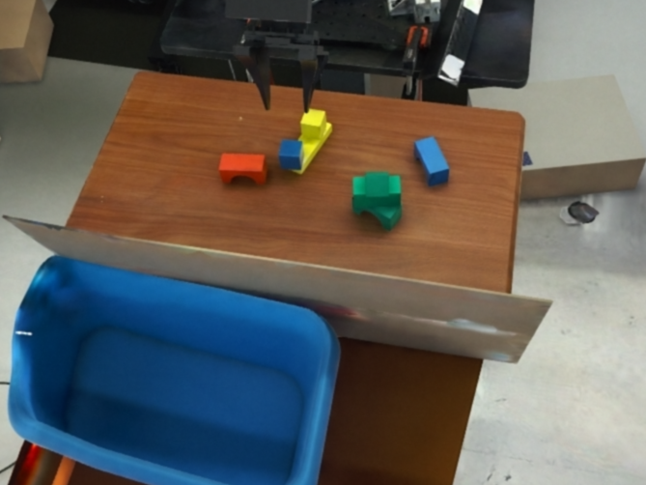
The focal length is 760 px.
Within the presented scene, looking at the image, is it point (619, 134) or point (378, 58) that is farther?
point (619, 134)

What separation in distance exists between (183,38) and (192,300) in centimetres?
51.4

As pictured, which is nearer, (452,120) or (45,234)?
(45,234)

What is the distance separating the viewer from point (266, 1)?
2.677 ft

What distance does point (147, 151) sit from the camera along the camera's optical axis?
1099mm

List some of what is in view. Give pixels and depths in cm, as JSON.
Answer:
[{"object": "yellow cube", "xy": [313, 127], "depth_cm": 104.7}, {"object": "long black strip", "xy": [439, 62], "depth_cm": 117.3}, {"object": "blue block", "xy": [290, 159], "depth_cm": 102.4}, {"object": "cardboard backdrop", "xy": [342, 305], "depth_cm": 91.3}, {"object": "blue tub", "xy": [220, 385], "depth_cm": 103.5}]

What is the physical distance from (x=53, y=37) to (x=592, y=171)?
1641 millimetres

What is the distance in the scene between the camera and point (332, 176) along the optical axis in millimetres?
1051

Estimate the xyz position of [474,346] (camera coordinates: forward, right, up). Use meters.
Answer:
(0.978, 0.196, -0.134)

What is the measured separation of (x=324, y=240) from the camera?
0.995 m

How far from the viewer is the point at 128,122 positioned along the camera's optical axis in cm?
113.2

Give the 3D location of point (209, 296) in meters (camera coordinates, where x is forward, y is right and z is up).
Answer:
(0.940, -0.140, -0.066)

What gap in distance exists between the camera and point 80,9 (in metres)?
2.424

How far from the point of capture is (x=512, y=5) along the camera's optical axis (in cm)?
125.4

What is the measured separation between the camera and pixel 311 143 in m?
1.066

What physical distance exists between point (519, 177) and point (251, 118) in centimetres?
39.5

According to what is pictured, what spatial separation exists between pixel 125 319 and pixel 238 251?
20.6 centimetres

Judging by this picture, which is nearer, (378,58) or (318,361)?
(318,361)
